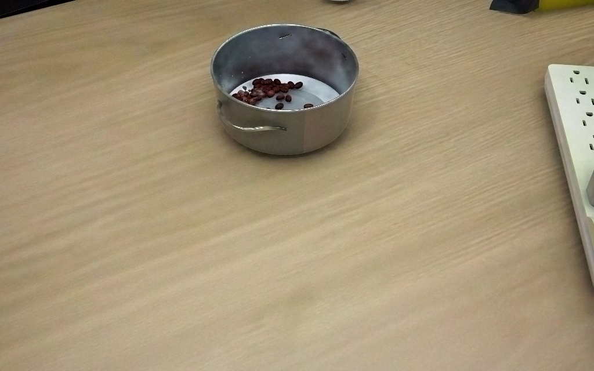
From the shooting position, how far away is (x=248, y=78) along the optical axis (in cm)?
65.2

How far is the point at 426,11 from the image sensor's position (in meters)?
0.75

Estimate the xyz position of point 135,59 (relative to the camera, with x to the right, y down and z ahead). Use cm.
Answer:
(-15.2, -11.9, 68.2)

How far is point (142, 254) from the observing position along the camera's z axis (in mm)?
515

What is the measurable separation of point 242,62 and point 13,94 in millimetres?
204

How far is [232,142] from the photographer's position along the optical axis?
601mm

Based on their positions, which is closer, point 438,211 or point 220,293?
point 220,293

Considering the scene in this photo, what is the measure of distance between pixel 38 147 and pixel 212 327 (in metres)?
0.23

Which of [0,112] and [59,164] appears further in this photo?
[0,112]

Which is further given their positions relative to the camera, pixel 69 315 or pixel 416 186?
pixel 416 186

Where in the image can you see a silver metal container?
[322, 124]

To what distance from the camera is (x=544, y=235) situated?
53.5cm

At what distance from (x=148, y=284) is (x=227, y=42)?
22.4 centimetres

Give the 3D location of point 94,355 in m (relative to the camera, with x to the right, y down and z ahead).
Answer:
(-0.127, 0.107, 0.456)

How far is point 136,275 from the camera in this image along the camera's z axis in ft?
1.65

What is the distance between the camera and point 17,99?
2.086ft

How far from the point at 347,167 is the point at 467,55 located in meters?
0.20

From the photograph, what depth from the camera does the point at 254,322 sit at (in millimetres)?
476
